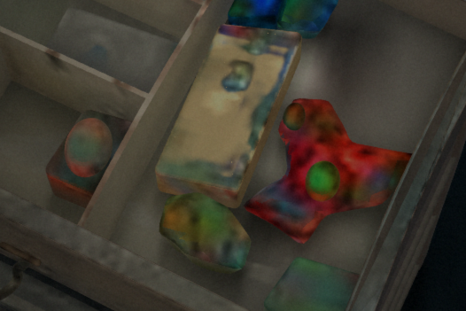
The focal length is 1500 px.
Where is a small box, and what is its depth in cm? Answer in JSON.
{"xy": [255, 59], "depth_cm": 48.0}
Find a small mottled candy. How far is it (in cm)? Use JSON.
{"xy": [225, 249], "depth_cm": 45.0}
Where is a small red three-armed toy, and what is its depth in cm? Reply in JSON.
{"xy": [309, 131], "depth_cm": 47.4}
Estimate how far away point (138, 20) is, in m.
0.507
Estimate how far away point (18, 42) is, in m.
0.467
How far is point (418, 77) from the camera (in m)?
0.495
